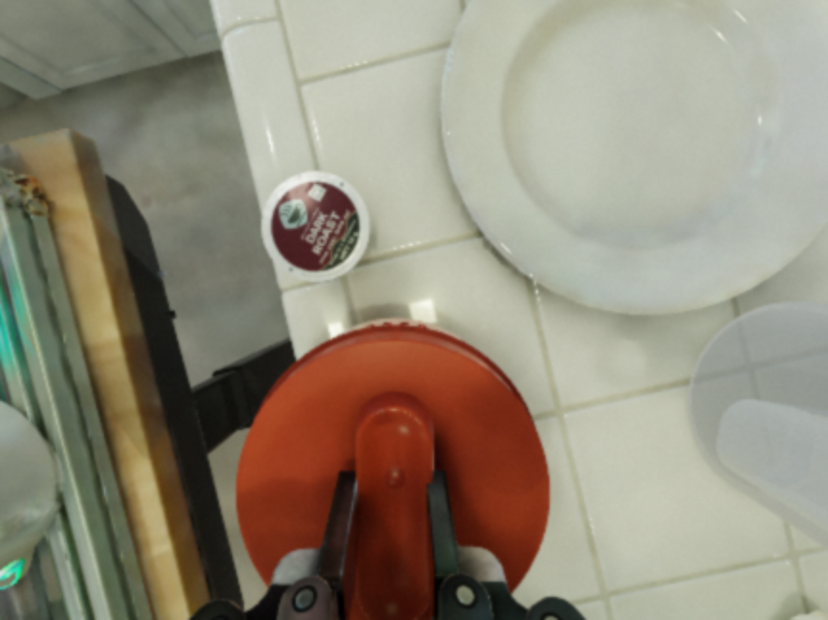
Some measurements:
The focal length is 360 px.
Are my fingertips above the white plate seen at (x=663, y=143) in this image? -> no
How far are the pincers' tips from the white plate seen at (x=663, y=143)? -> 8.7 inches
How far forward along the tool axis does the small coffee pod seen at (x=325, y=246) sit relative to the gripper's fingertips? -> 2.3 inches
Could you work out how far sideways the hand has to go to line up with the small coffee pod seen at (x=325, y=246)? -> 1.3 inches to the left
